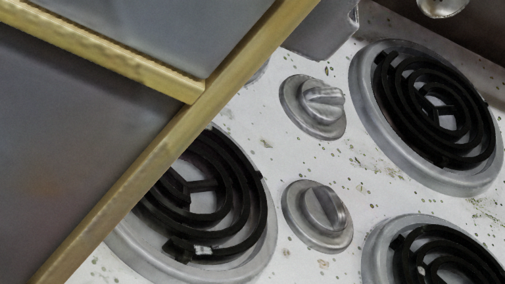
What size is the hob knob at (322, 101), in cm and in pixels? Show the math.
Physical span ≈ 3.5 cm
Opposite edges: (297, 90), (343, 112)
Apparent span = √((343 − 297)² + (112 − 90)²) = 51 px
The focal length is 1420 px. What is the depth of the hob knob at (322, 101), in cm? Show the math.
Depth = focal length × physical span ÷ apparent span = 1420 × 3.5 ÷ 51 = 97.5 cm
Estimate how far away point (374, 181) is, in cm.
94.8
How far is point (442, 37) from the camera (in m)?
1.107
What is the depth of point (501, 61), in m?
1.127
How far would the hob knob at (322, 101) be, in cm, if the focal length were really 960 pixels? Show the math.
Depth = focal length × physical span ÷ apparent span = 960 × 3.5 ÷ 51 = 65.9 cm
